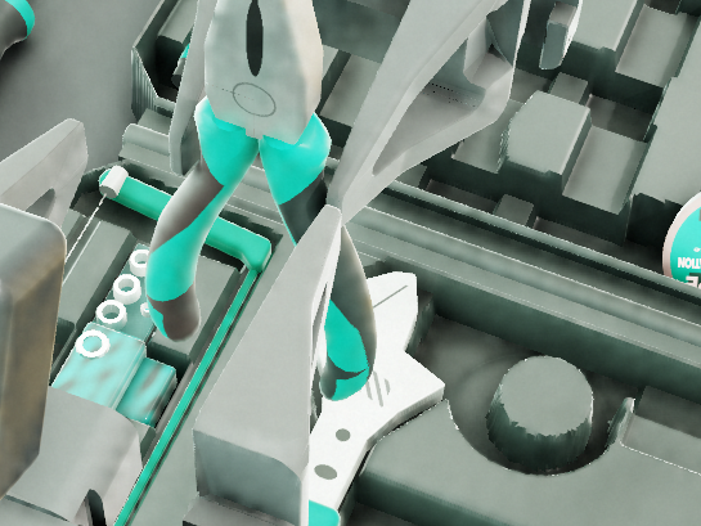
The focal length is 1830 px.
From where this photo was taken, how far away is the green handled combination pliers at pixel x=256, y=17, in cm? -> 37.8 centimetres
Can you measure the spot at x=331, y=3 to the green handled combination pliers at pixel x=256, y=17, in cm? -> 10.7 centimetres
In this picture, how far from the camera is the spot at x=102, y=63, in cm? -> 73.0 centimetres
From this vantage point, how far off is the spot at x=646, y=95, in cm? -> 71.5 centimetres
